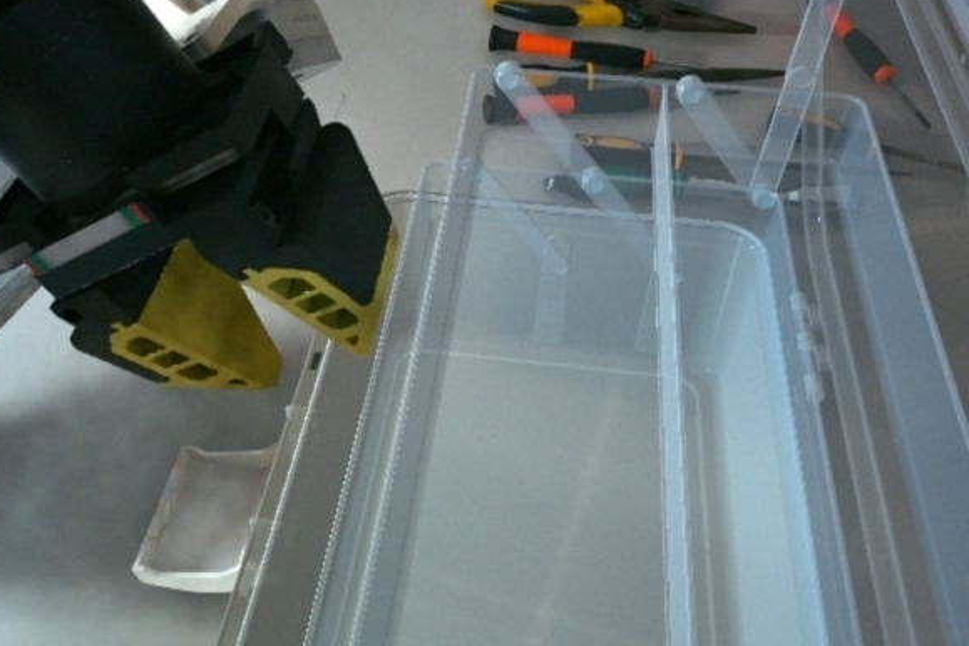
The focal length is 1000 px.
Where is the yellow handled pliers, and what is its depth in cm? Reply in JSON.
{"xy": [628, 12], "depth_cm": 61.4}
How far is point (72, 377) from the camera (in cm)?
41.1
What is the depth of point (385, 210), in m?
0.313
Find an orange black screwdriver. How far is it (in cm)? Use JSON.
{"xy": [589, 49], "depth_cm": 58.3}
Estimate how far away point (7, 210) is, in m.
0.303
